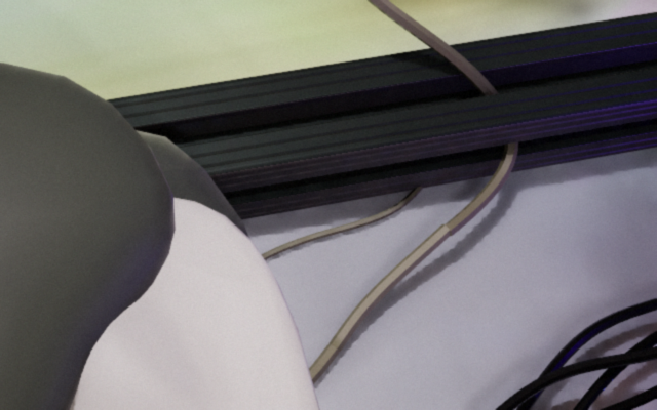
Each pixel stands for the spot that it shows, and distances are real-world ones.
Distance from pixel <214, 168> to pixel <544, 243>? A rough figure will do. Don't use digits.
eight centimetres

I'd like the distance from the camera to pixel <287, 359>. A rough figure will do. Don't use digits.
forty centimetres

From this vantage point, how far off is pixel <214, 168>? A rough figure will do. Don't use digits.
forty-seven centimetres

Looking at this photo, what's the depth of pixel <270, 18>? A rough figure will do. Don't use digits.
fifty-three centimetres

Distance between pixel <287, 359> and pixel <390, 140> please
A rough figure will do. Don't use digits.
nine centimetres

Camera-to-pixel <390, 140> range? A rough figure will do. Don't use digits.
forty-eight centimetres

Pixel <649, 238> to pixel <270, 18>, how far? A rough figure will do. Don't use digits.
eleven centimetres

For this image, determine the depth of pixel <627, 139>. A rough figure will do. Don't use digits.
fifty-one centimetres

